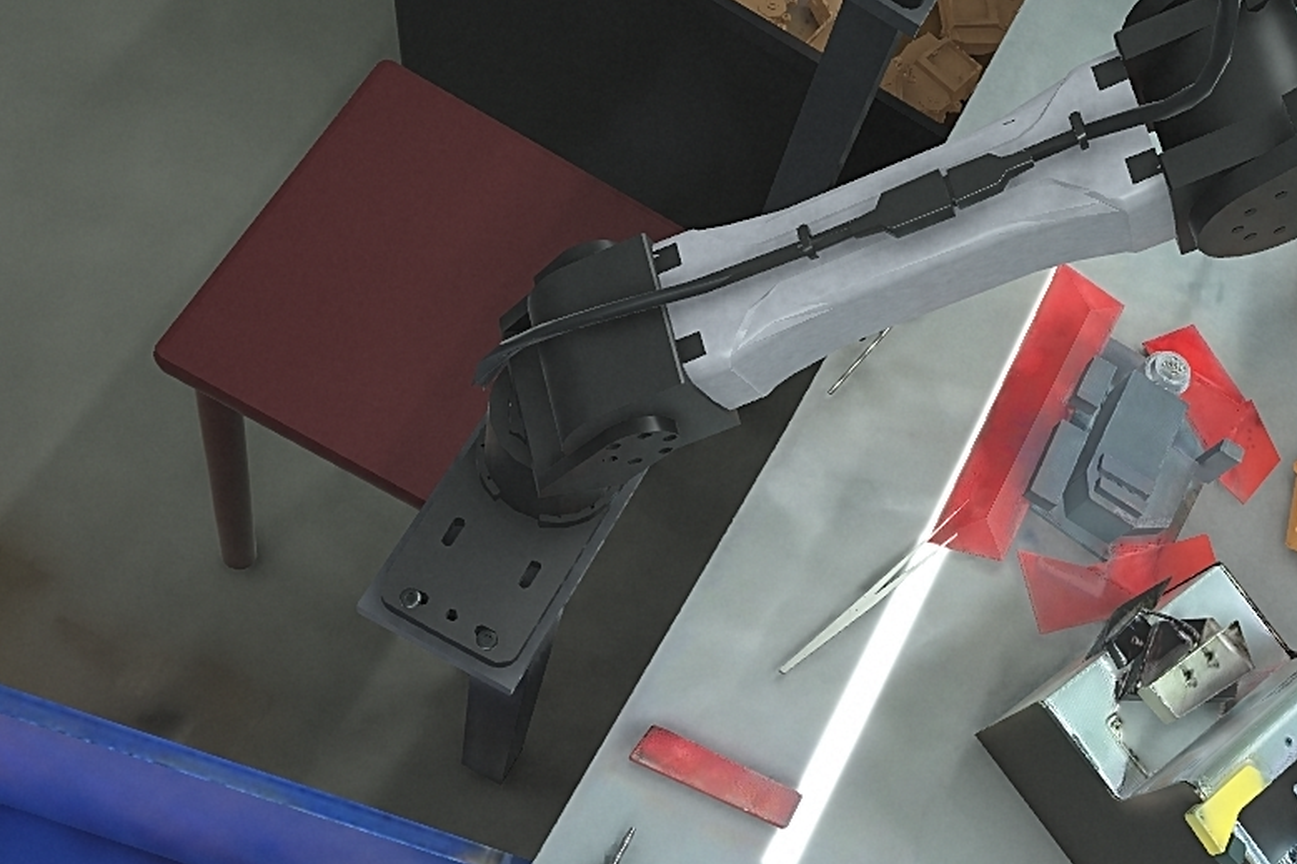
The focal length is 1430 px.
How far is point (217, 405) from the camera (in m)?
1.041
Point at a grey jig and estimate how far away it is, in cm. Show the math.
Location: (1134, 420)
Edge pixels: (1063, 533), (1190, 381)
Size in the image = sqrt((1190 - 1063)^2 + (533 - 381)^2) = 198 px
Actual size ≈ 11.2 cm
Distance from the camera = focal length * actual size / size in the image = 1430 * 11.2 / 198 = 80.9 cm
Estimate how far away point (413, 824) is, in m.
0.682
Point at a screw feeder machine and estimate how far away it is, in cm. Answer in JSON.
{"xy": [1217, 853], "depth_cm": 58.0}
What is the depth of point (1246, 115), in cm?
50.4
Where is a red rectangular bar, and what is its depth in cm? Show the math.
Location: (668, 761)
Edge pixels: (639, 740), (794, 813)
Size in the image = sqrt((794 - 639)^2 + (813 - 740)^2) = 171 px
Actual size ≈ 8.1 cm
Distance from the camera = focal length * actual size / size in the image = 1430 * 8.1 / 171 = 67.7 cm
